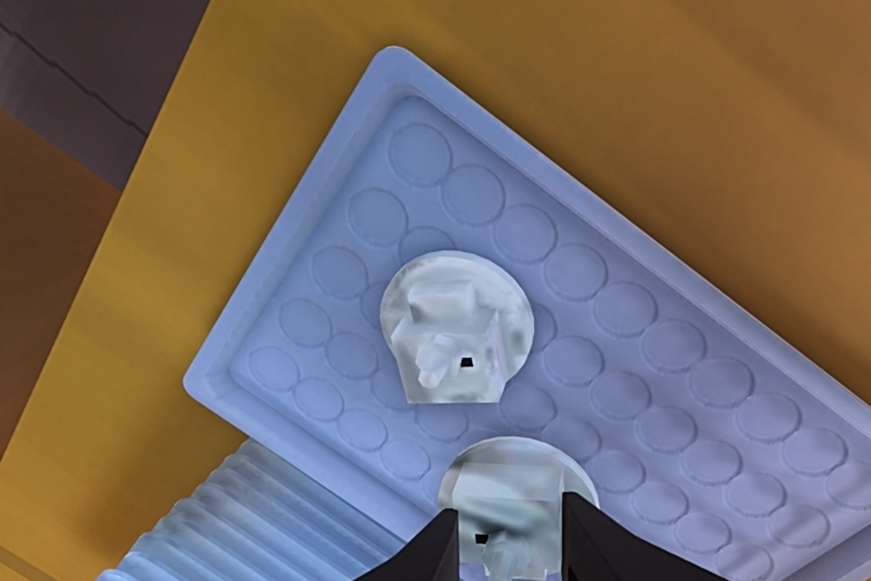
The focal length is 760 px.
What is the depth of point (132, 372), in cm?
21.0
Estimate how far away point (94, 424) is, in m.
0.22
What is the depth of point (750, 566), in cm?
17.7
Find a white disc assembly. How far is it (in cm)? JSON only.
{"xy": [472, 351], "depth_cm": 14.7}
